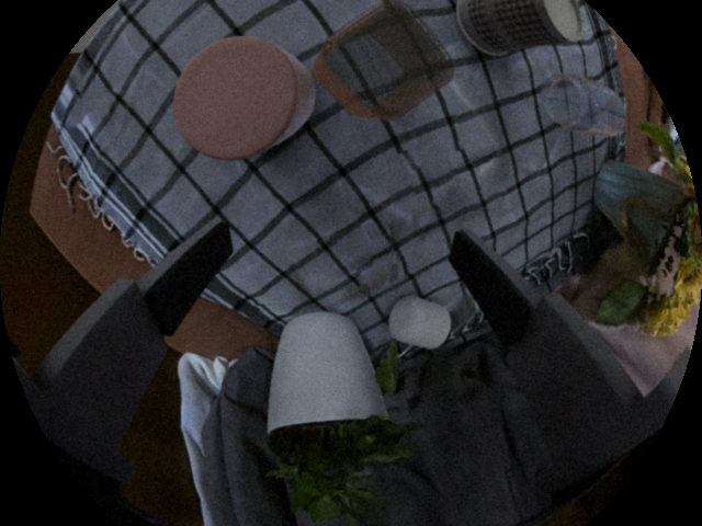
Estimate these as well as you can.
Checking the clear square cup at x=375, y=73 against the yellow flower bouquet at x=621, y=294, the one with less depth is the clear square cup.
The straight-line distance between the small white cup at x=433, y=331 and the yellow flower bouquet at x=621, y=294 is 301 millimetres.
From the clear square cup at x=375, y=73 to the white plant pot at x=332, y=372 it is 254 millimetres.
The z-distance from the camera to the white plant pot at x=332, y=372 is 238 millimetres.
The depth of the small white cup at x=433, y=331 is 292 millimetres.
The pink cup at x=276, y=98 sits 81 millimetres from the camera.
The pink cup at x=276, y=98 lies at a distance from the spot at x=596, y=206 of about 532 millimetres.
